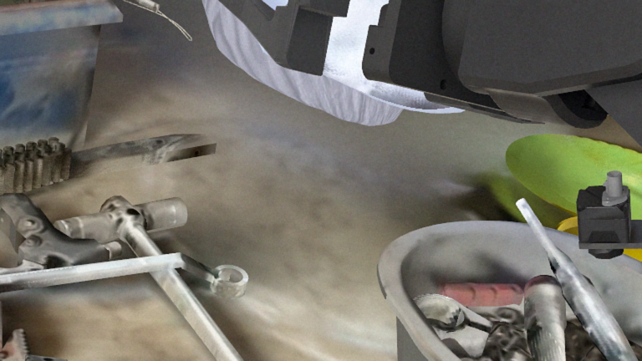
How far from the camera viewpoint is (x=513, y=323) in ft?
2.80

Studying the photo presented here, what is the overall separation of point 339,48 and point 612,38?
0.61 m

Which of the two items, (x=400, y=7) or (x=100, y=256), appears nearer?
(x=400, y=7)

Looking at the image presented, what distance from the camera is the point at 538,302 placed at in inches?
33.10

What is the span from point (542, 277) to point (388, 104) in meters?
0.26

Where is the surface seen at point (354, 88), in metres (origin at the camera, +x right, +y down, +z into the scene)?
(0.024, -0.068, 1.069)

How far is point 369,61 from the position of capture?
0.51m

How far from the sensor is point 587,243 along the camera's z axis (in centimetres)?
72.3

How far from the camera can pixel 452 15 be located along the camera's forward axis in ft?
1.69

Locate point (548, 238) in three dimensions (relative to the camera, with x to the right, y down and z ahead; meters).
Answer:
(0.136, 0.035, 0.864)

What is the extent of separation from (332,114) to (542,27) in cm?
67.1

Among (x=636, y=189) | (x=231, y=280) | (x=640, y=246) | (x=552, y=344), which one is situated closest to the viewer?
(x=640, y=246)

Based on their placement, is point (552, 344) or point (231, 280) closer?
point (552, 344)

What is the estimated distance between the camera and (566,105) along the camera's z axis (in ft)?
1.62

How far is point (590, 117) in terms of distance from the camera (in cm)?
50.6

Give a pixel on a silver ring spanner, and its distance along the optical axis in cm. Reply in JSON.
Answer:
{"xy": [26, 279], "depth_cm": 86.1}

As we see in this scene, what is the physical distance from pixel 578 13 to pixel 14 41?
0.55 meters

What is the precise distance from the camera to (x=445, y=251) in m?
0.86

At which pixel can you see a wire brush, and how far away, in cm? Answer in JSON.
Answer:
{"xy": [38, 168], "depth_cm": 95.1}

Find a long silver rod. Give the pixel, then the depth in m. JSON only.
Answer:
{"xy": [595, 327], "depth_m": 0.831}
